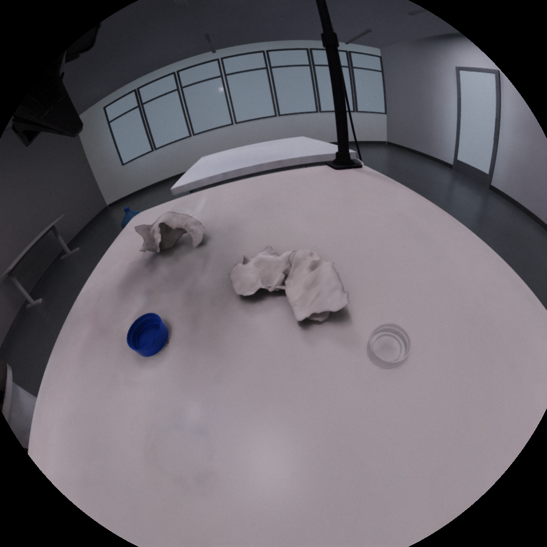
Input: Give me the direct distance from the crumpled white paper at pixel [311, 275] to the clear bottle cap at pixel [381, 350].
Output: 7.5 centimetres
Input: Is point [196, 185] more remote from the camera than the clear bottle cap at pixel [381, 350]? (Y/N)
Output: Y
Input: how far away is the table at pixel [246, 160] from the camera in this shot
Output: 65.0 centimetres
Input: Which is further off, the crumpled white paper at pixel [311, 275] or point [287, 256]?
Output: point [287, 256]
